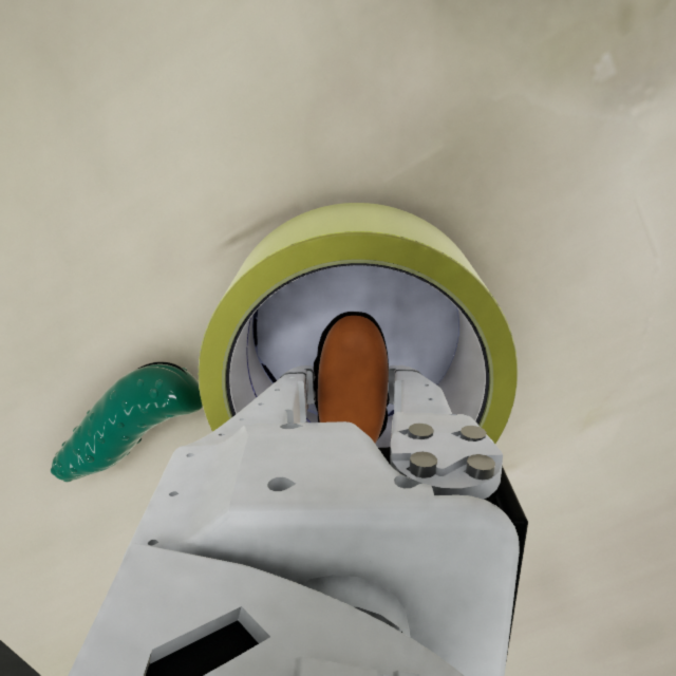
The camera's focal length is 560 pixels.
Query: Report the depth value at the green cucumber near 119,421. Measure in millimeters.
Result: Somewhere near 204 millimetres.
Query: Report the depth value at the brown oval toy near 357,353. Measure in millimeters.
Result: Somewhere near 164 millimetres.
Query: Report the depth value at the point at 78,244. Measure in millimeters.
Result: Somewhere near 204 millimetres.
